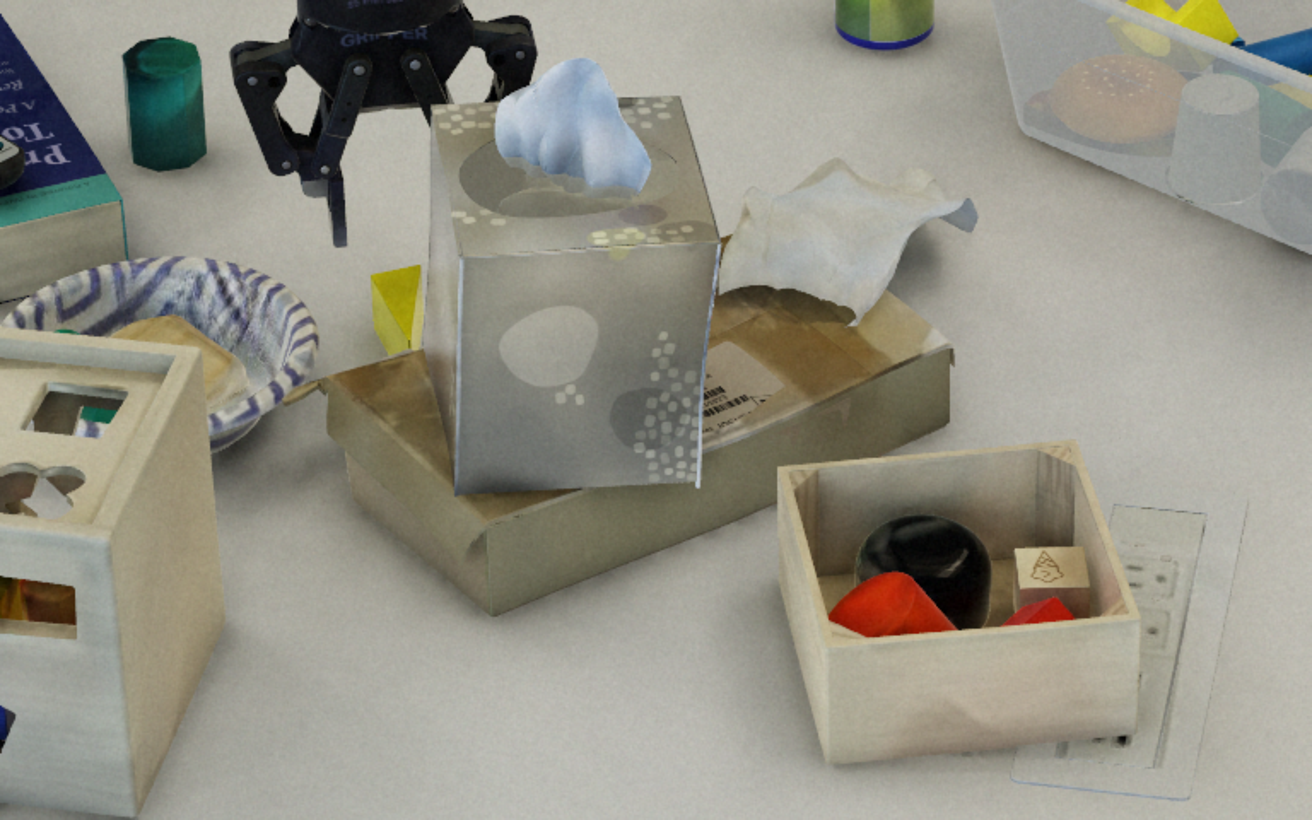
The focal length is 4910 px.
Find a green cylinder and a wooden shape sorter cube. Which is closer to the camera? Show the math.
Green cylinder: pixel (171, 115), depth: about 242.5 cm
Wooden shape sorter cube: pixel (125, 660), depth: about 197.6 cm
Compare the depths: 197.6 < 242.5
Closer: wooden shape sorter cube
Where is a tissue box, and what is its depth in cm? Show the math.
Location: (566, 181)
Edge pixels: (564, 488), (580, 58)
Span in the image = sqrt((580 - 564)^2 + (488 - 58)^2) = 430 px
True span: about 19.1 cm
Distance = focal length * true span / span in the image = 4910 * 19.1 / 430 = 218.1 cm
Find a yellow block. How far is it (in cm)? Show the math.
Location: (388, 291)
Edge pixels: (372, 311), (423, 308)
Span in the image = sqrt((423 - 372)^2 + (311 - 308)^2) = 51 px
True span: about 2.4 cm
Distance = focal length * true span / span in the image = 4910 * 2.4 / 51 = 231.1 cm
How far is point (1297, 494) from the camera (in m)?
2.191
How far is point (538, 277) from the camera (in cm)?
204.4
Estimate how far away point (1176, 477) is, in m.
2.204
